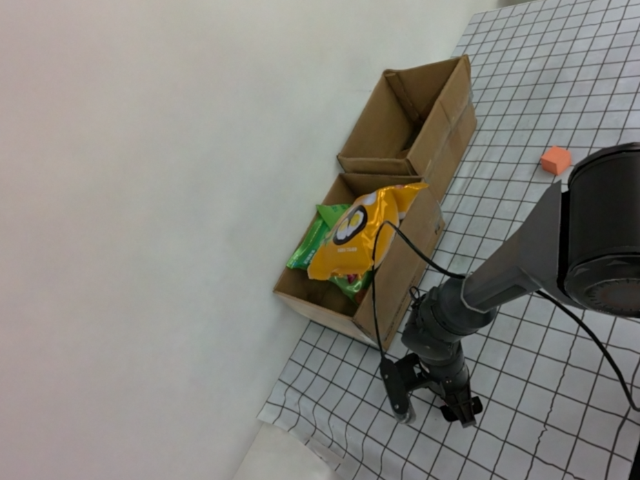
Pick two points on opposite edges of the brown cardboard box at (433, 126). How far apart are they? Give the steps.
Physical span ≈ 25.0 cm
Edge pixels: (370, 96), (468, 143)
Span in the image = √((468 - 370)² + (143 - 96)²) = 109 px
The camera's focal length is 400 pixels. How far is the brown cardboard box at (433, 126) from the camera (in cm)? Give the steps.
Depth = focal length × physical span / span in the image = 400 × 25.0 / 109 = 91.7 cm
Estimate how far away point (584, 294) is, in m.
0.240
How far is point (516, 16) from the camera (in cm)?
109.6
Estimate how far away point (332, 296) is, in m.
0.893
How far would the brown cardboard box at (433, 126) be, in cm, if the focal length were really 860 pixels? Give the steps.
Depth = focal length × physical span / span in the image = 860 × 25.0 / 109 = 197.2 cm
